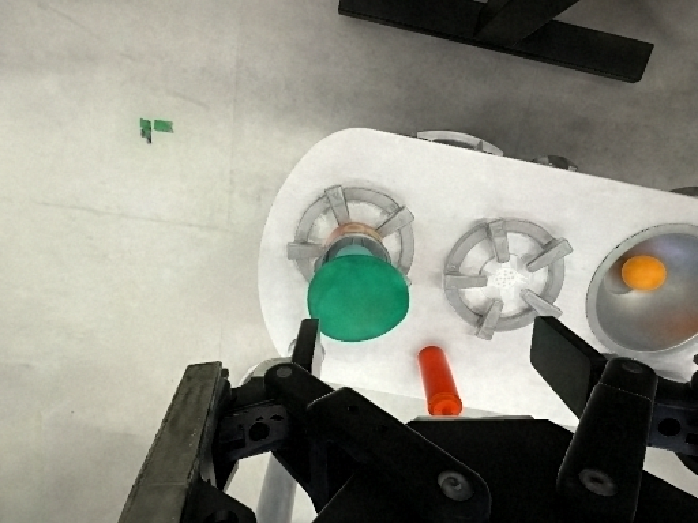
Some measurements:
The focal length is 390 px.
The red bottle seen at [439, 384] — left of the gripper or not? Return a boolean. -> False
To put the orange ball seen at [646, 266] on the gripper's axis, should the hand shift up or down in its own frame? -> Down
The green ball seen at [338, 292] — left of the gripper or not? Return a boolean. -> True
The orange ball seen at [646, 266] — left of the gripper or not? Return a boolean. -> False
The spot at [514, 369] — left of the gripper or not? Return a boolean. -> False
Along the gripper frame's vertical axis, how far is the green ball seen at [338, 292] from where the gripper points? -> 1.2 cm down
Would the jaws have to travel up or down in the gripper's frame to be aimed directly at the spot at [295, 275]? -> Down
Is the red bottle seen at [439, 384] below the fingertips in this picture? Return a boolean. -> True
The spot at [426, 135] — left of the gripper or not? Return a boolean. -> False
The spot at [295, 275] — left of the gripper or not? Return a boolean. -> True
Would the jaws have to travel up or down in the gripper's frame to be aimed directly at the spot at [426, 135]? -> Up
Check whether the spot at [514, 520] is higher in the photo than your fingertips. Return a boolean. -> False
